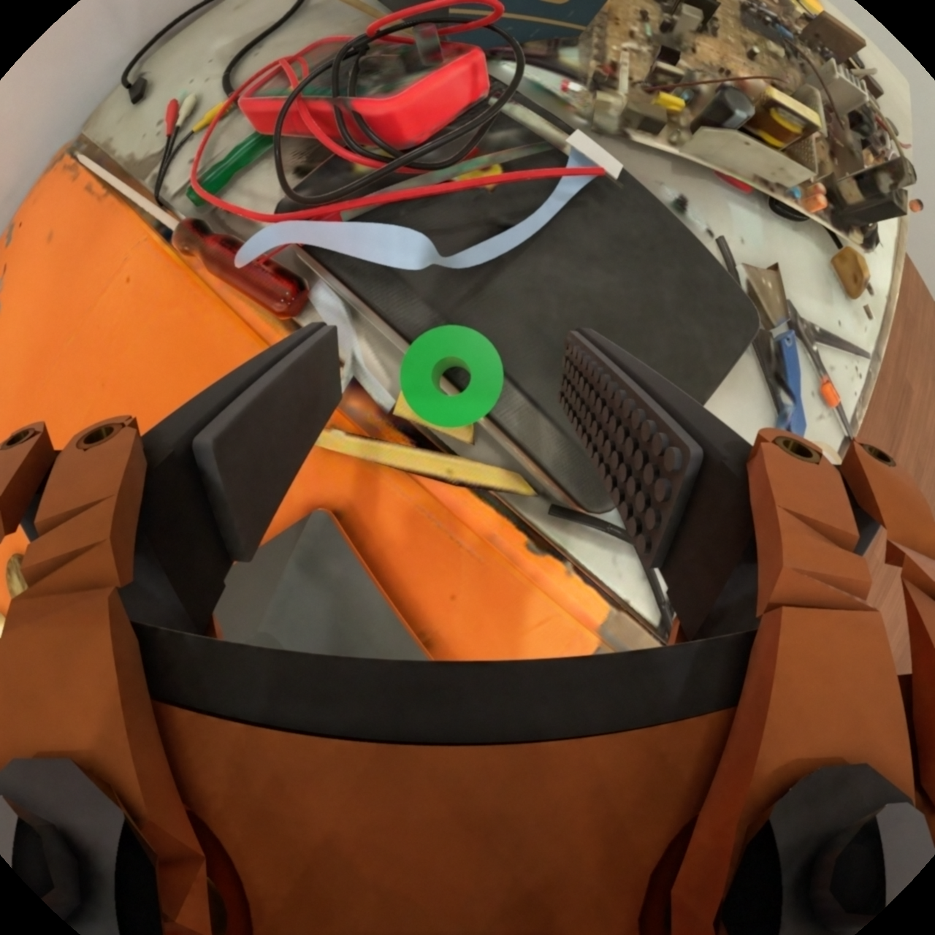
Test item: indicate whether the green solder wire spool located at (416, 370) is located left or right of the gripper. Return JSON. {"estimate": "left"}
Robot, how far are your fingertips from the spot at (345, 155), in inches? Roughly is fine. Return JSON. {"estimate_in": 5}
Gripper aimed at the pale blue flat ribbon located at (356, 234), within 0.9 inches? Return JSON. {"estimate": false}
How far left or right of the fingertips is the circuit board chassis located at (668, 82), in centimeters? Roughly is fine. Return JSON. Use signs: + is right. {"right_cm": 14}
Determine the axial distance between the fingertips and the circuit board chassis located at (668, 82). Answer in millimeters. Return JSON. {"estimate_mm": 157}
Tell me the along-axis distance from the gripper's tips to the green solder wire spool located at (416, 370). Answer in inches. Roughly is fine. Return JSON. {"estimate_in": 1}
